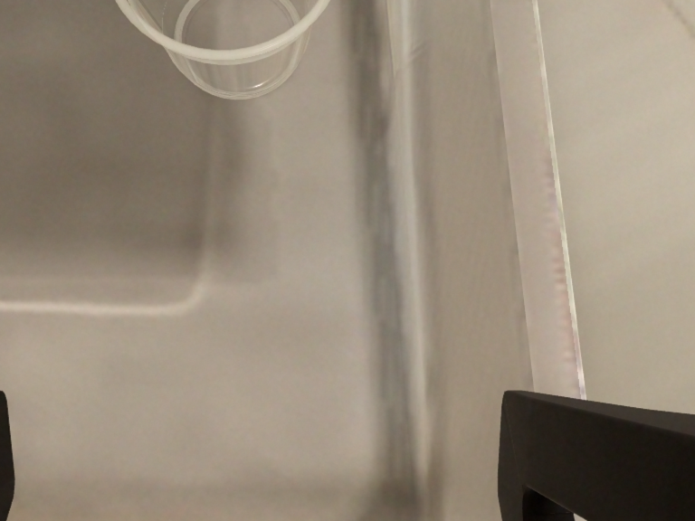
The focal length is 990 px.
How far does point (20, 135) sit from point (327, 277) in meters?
0.079

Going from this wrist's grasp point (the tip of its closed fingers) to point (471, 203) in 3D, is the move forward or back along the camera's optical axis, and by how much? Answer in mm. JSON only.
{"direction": "forward", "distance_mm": 59}

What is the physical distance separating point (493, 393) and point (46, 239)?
0.363ft

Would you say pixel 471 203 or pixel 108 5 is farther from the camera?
pixel 108 5

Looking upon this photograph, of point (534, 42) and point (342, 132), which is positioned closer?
point (534, 42)

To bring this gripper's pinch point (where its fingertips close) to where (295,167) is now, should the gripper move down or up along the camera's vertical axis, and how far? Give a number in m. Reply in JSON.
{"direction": "up", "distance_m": 0.044}

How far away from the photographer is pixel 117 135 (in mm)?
231

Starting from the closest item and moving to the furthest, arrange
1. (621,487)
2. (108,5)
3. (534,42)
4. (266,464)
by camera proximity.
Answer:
1. (621,487)
2. (534,42)
3. (266,464)
4. (108,5)

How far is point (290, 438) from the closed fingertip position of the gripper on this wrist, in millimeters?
95

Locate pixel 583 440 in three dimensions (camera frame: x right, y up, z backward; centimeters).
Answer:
(2.1, -1.6, -8.9)

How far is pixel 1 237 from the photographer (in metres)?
0.225

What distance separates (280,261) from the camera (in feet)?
0.743

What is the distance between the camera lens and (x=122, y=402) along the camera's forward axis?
0.219 metres

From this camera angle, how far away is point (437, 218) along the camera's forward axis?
0.201 m

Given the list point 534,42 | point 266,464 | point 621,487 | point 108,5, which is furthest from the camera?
point 108,5

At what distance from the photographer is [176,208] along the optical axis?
0.228m

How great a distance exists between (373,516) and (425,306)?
0.048 metres

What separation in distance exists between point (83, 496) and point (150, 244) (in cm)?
5.8

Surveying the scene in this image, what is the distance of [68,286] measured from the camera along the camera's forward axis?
22.3cm

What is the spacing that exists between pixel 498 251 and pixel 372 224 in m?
0.060

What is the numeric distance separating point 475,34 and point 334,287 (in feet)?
0.231

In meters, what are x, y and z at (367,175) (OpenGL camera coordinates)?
(0.005, 0.020, -0.231)

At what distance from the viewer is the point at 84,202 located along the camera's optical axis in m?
0.227

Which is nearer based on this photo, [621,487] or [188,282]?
[621,487]

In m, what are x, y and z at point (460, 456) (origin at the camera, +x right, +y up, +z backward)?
(0.022, -0.038, -0.192)

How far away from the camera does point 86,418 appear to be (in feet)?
0.714

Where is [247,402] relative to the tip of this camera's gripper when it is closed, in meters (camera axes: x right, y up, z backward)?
(-0.011, -0.009, -0.095)
